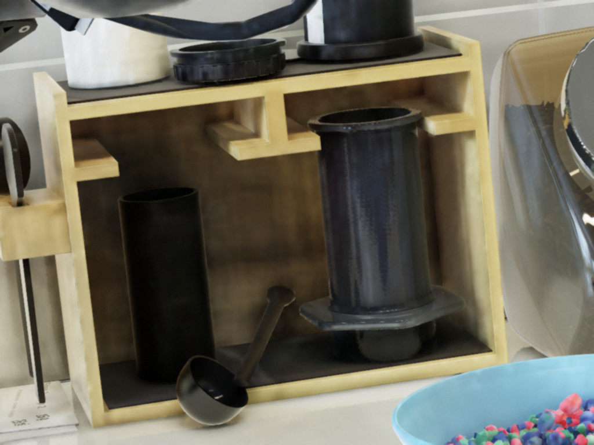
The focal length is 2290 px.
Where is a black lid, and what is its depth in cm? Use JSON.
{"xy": [191, 59], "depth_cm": 132.9}
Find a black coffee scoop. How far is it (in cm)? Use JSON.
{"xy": [210, 384], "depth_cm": 133.4}
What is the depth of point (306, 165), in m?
1.455
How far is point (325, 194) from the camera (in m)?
1.378
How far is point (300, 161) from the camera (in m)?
1.454
